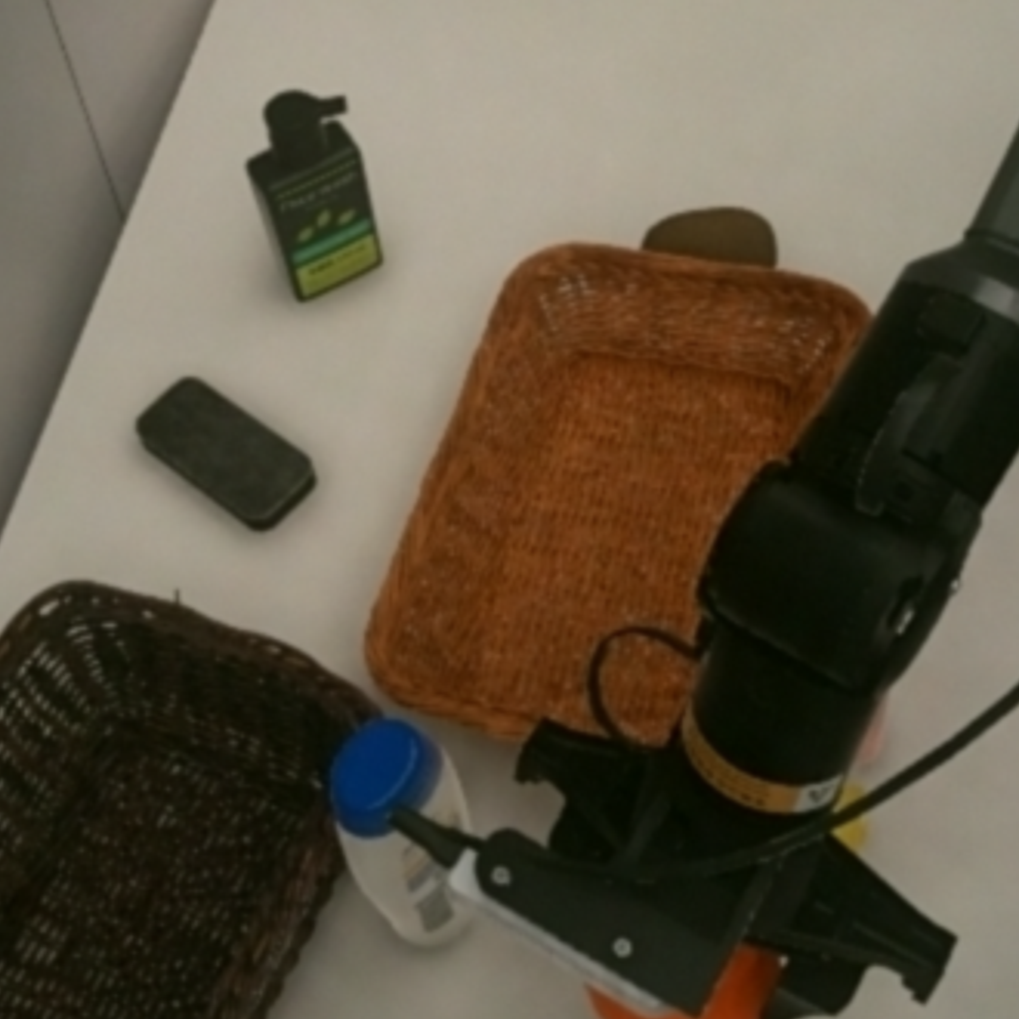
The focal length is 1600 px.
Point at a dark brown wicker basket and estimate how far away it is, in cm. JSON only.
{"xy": [236, 668], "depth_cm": 75.7}
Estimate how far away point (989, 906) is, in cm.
72.3
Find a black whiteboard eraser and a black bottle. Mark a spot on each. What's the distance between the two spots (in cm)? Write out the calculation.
Black whiteboard eraser: at (270, 477), depth ≈ 89.6 cm
Black bottle: at (316, 233), depth ≈ 94.5 cm
Gap in the image plane ≈ 14.5 cm
Depth gap = 94.5 − 89.6 = 4.9 cm
Total distance = √(gap in the image plane² + depth gap²) = √(14.5² + 4.9²) = 15.3 cm
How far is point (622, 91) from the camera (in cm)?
105.2
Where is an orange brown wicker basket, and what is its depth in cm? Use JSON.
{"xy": [742, 288], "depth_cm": 86.5}
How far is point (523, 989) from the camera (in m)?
0.733
